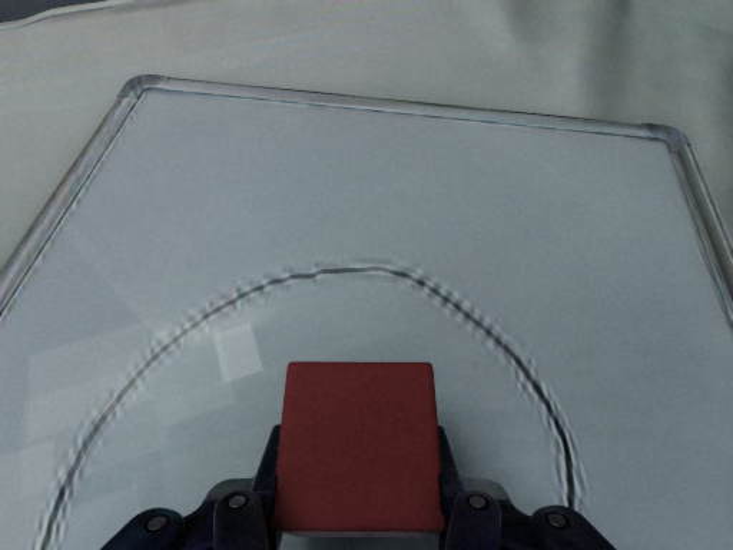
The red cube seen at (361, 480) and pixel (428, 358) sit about 8.9 centimeters from each other.
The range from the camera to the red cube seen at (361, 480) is 12.6 centimeters.
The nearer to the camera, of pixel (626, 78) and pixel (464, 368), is pixel (464, 368).
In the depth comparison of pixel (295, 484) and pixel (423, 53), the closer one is pixel (295, 484).
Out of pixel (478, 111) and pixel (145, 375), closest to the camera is pixel (145, 375).
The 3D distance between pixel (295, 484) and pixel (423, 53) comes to 35.2 centimeters.
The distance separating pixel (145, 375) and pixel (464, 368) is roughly 14.9 centimeters.
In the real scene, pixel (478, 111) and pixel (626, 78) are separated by 14.7 centimeters, point to point.
